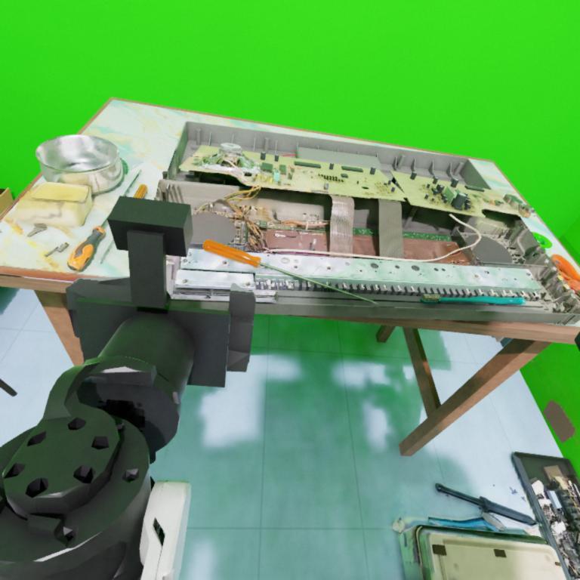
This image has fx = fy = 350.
i need the depth for the pale yellow block at (x=54, y=210)
(in cm)
54.4 cm
Find the distance between the large green circuit board at (x=342, y=174) and the silver metal bowl at (x=98, y=172). (in cm)
43.2 cm
How far is the silver metal bowl at (x=98, y=172) from where the picture was taken in cm?
58.9 cm
Say how far the surface at (x=7, y=358) is from the pale yellow block at (x=54, y=210). (in cm)
101.5 cm
the depth at the surface at (x=30, y=383) in cm?
120.3 cm
How far is the large green circuit board at (x=342, y=174) from where the picture was taken in cm?
68.5 cm
Distance of the surface at (x=7, y=358) from the lens in cm?
124.8 cm
